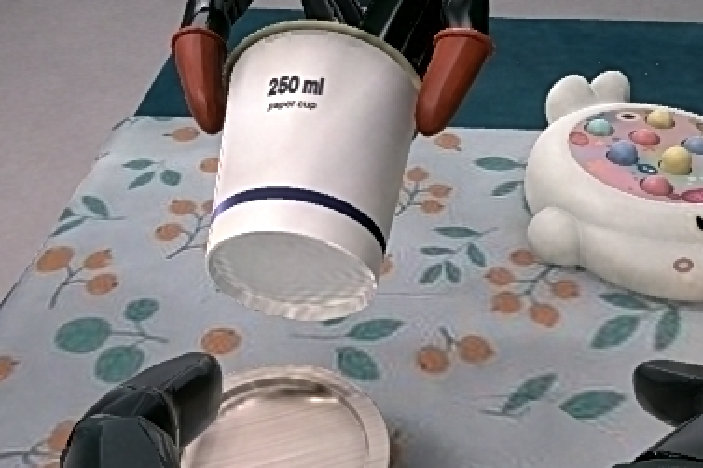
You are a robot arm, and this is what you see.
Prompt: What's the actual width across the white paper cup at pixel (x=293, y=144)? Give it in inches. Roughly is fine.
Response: 2 inches

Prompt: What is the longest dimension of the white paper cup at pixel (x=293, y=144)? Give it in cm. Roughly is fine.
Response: 10 centimetres

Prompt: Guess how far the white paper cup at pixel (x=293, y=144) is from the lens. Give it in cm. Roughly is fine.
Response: 23 centimetres

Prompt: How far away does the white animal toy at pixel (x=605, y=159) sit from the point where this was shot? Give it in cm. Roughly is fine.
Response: 59 centimetres

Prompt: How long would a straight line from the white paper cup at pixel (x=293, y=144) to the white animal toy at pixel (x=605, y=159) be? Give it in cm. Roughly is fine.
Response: 41 centimetres

